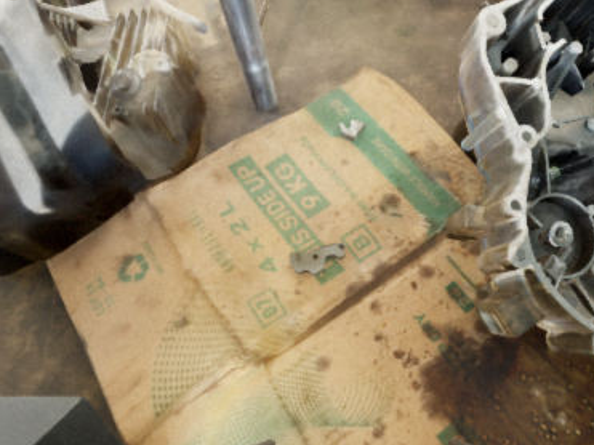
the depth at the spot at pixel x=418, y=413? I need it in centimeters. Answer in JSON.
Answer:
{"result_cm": 30.2}
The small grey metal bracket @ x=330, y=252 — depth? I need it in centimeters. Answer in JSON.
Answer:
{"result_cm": 38.8}
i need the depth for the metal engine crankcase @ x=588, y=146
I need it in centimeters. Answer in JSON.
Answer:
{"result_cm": 35.1}
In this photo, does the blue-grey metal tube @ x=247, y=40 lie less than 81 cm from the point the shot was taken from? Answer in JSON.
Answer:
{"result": true}
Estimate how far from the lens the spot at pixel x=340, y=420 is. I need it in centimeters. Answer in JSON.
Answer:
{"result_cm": 30.5}
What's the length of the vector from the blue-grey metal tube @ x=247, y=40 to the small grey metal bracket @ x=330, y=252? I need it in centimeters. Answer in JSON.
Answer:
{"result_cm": 33.3}
